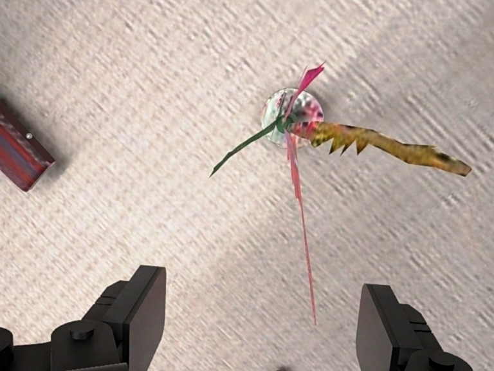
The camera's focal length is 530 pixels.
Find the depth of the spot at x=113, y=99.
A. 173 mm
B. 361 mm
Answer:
B
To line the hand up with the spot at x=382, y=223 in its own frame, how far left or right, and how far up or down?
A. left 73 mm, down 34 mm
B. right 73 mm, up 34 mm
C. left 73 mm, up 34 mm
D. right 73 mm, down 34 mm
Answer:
D
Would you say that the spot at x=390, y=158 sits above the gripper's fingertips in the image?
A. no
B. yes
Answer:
B
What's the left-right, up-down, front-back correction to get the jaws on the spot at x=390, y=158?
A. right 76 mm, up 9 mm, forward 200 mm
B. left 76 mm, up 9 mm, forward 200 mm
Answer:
A
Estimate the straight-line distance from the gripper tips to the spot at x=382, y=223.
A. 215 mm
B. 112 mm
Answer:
A
